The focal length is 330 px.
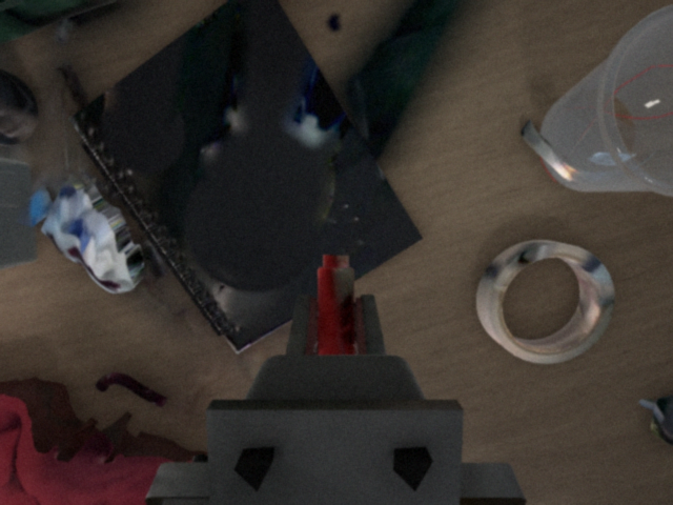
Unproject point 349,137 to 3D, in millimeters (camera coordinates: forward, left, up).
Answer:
(259, -10, 91)

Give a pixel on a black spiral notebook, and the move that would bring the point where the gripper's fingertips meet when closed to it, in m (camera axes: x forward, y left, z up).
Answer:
[239,189], offset (0.133, 0.079, 0.075)

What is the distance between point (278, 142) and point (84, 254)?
184 millimetres

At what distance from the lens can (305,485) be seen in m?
0.035

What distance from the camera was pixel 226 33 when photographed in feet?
0.819

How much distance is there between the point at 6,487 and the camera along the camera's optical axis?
0.846ft

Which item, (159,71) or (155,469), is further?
(155,469)

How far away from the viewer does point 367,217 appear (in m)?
0.268

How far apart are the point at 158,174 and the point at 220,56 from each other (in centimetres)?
10.4

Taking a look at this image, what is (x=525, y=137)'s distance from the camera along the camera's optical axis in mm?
262

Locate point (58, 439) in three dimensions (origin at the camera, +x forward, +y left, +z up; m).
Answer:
(0.276, 0.234, -0.157)

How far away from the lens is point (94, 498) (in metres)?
0.274

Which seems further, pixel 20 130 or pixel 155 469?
pixel 155 469

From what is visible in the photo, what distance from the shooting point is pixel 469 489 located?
0.201ft

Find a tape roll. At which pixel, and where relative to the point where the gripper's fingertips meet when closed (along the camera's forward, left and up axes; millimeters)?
(583, 332), offset (136, -202, -42)

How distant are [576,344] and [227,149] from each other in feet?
1.058

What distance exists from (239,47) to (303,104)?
64 millimetres

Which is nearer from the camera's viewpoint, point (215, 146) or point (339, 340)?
point (339, 340)

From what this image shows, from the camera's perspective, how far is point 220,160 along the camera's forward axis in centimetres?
26.3
